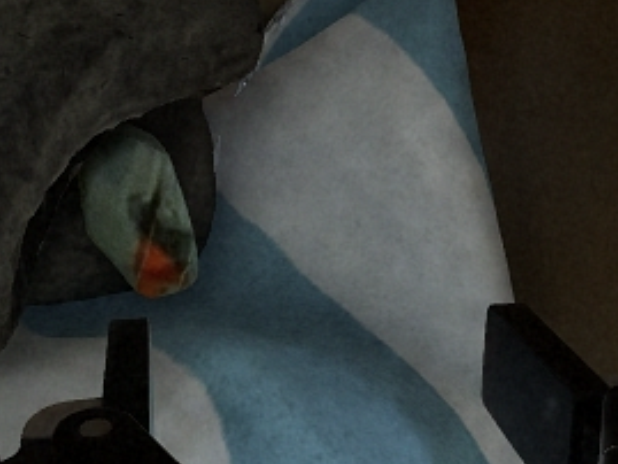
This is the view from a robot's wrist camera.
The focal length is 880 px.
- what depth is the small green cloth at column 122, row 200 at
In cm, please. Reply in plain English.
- The distance from the camera to the small green cloth at column 122, row 200 comes out to 30.1 cm.
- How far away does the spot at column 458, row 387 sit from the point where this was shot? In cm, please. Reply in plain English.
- From where the picture was taken, the spot at column 458, row 387 is about 28.6 cm away.
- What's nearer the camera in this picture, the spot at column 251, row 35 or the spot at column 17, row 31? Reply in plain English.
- Of the spot at column 251, row 35 and the spot at column 17, row 31, nearest the camera position is the spot at column 17, row 31.
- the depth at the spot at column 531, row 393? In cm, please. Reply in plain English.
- Measured from the camera, the spot at column 531, row 393 is 15.4 cm away.
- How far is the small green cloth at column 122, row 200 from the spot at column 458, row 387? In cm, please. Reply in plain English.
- The small green cloth at column 122, row 200 and the spot at column 458, row 387 are 12.7 cm apart.
